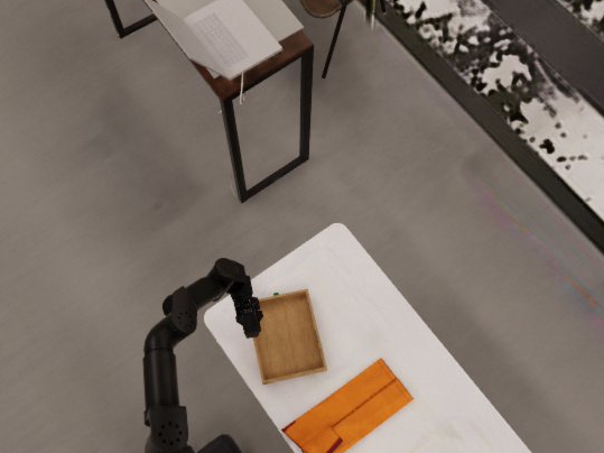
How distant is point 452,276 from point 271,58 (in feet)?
4.406

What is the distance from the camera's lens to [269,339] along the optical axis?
2.214 meters

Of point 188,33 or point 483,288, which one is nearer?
point 188,33

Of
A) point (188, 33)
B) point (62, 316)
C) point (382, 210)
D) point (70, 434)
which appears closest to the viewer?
point (188, 33)

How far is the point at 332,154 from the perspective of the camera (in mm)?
3324

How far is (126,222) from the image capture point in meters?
3.179

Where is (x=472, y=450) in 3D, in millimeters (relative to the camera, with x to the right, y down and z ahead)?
(532, 700, 2110)

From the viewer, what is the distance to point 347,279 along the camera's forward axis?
230.8cm

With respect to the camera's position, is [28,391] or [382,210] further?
[382,210]

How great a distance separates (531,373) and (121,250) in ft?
6.352

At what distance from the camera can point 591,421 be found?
287.9 centimetres

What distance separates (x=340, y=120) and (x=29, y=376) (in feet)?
6.276

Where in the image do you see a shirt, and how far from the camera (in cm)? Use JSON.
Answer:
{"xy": [372, 395], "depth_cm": 215.7}

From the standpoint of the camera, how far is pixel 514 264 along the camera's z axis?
3.129 metres

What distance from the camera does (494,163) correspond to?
130.56 inches

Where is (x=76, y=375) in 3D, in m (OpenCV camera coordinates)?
(-1.002, 0.661, 2.912)

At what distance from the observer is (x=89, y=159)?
10.822ft

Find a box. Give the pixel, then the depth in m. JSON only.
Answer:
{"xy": [281, 323], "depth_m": 2.234}

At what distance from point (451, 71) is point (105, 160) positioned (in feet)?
6.001
